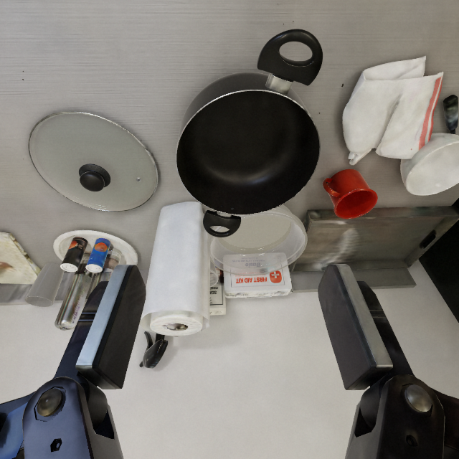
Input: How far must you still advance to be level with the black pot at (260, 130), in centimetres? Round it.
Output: Approx. 42 cm.
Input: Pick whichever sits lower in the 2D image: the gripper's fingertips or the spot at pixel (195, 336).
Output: The spot at pixel (195, 336).
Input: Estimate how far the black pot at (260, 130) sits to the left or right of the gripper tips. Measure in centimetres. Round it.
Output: Right 6 cm.
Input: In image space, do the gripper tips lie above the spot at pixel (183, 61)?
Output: No.
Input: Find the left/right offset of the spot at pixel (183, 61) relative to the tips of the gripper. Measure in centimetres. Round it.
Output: Left 7 cm.
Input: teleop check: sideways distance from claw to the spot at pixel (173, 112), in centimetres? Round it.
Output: Left 10 cm.
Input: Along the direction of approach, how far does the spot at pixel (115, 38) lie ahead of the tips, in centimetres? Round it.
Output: Approx. 40 cm.
